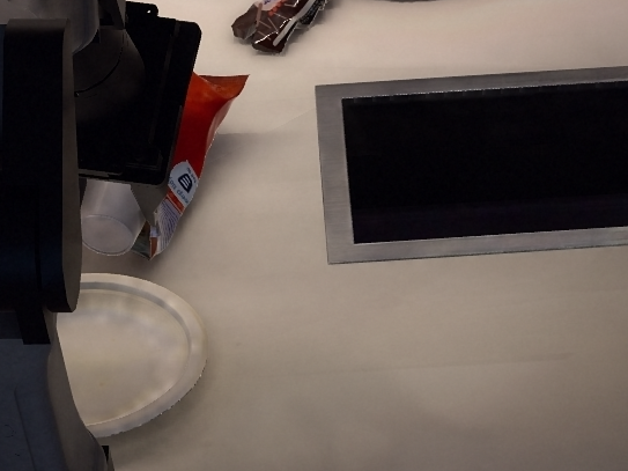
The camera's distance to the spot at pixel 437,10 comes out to 2.04 m.
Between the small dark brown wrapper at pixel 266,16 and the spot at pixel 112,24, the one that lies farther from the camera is the small dark brown wrapper at pixel 266,16.
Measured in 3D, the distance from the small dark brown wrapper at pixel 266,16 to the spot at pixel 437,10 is 0.12 m.
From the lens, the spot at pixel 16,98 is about 1.27 m away.
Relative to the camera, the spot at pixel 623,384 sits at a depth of 1.73 m.
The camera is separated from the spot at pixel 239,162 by 1.91 m.
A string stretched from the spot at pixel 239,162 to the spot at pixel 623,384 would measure 0.32 m.
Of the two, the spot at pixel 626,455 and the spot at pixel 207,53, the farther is the spot at pixel 207,53.
